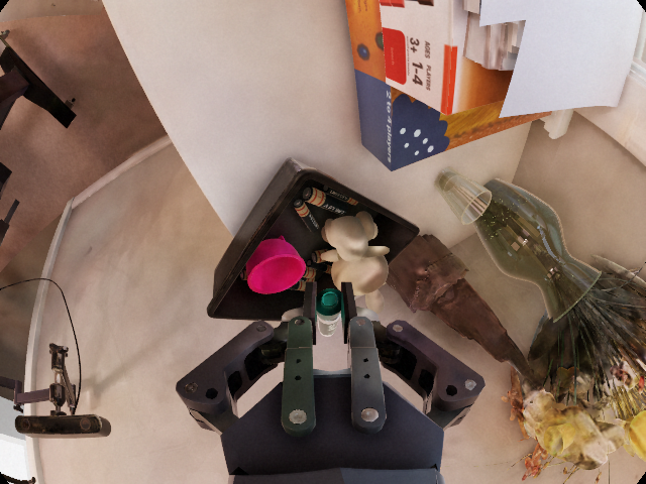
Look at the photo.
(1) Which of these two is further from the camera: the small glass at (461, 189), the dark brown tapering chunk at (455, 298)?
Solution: The dark brown tapering chunk.
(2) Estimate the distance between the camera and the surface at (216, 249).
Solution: 23.2 inches.
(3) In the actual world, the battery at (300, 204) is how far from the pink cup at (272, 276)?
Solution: 3.5 inches.
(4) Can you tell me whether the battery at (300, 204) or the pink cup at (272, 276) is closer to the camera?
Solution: The battery.
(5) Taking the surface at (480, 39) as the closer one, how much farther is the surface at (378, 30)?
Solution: 1.8 inches.
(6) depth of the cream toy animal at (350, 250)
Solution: 9.9 inches.
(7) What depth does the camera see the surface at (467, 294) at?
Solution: 13.4 inches.
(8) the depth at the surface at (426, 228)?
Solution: 15.5 inches.
